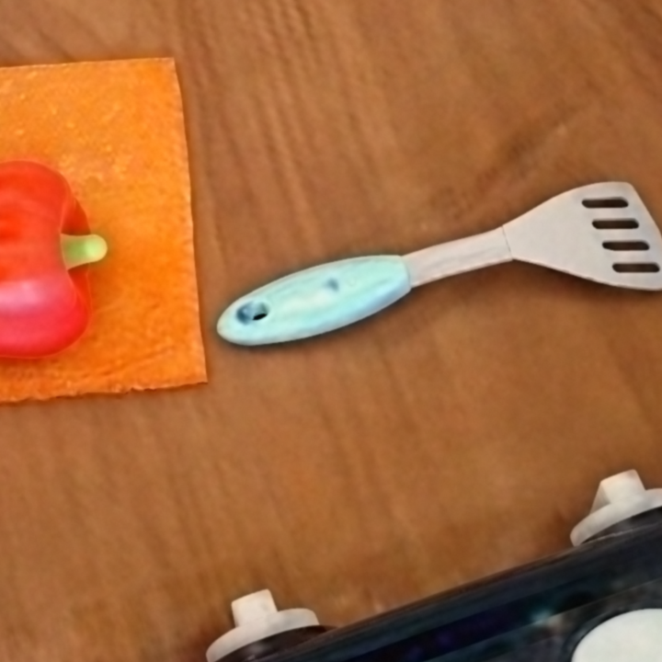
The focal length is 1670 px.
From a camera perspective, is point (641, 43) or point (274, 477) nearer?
point (274, 477)

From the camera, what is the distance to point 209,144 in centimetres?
48.7

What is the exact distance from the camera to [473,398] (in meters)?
0.45

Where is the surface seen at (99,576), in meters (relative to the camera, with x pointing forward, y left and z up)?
(0.428, 0.059, -0.062)

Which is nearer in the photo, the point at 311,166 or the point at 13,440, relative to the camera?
the point at 13,440

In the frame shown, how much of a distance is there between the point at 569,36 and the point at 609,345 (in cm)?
10.5

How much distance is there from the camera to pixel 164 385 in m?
0.45

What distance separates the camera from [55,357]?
1.485 ft

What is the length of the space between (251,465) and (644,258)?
0.12 meters

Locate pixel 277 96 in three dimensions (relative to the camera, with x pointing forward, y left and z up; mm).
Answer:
(495, 16, 70)

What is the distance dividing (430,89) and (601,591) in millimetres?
177

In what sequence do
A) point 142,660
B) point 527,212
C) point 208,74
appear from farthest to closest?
point 208,74 > point 527,212 > point 142,660

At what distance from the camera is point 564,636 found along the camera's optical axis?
14.95 inches

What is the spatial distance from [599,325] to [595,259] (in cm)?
1.8

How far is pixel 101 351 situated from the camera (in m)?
0.45

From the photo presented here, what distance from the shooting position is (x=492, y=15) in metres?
0.51

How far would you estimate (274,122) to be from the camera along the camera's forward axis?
491 millimetres
